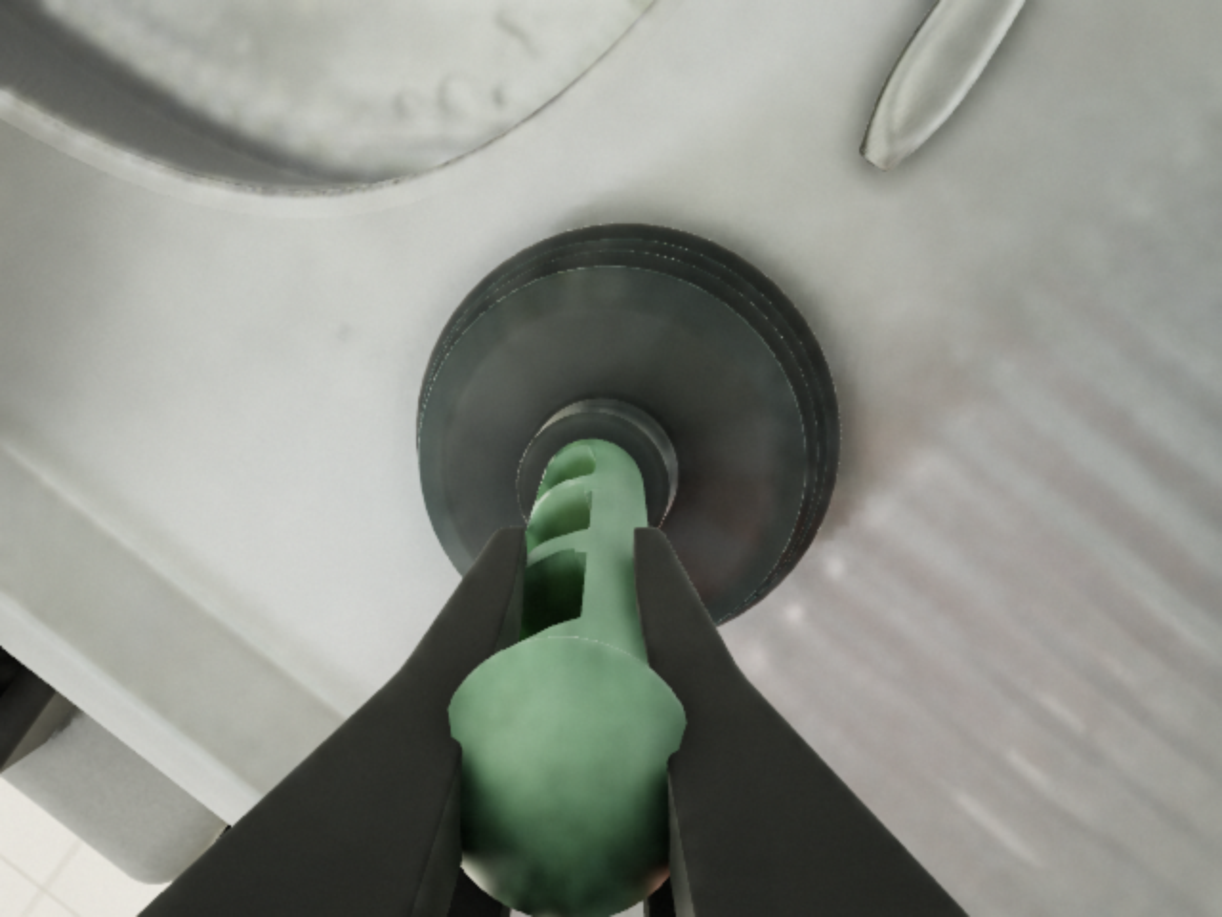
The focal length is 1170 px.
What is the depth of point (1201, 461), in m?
0.261
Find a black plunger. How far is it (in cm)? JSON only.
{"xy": [613, 386], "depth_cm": 21.8}
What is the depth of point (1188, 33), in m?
0.248
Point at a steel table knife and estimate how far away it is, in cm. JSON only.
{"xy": [946, 37], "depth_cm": 24.9}
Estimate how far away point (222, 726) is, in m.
0.280
